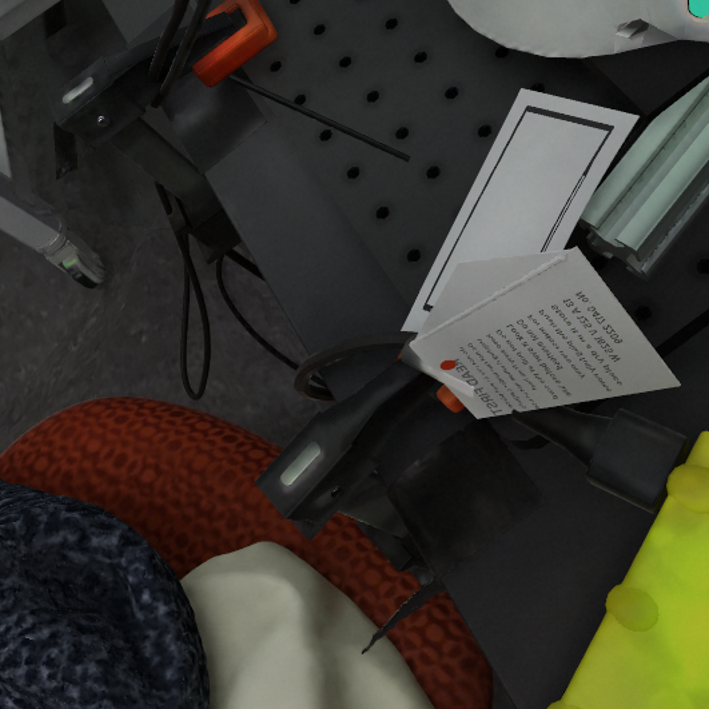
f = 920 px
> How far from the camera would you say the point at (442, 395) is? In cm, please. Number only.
31.3
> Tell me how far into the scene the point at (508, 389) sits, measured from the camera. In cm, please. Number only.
27.7
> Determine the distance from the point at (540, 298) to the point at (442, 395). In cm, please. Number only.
8.5
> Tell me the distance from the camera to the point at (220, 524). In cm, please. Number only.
70.0
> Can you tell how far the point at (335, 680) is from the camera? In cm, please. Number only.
55.7
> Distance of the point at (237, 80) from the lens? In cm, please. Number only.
22.8
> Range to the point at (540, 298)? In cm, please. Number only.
23.6
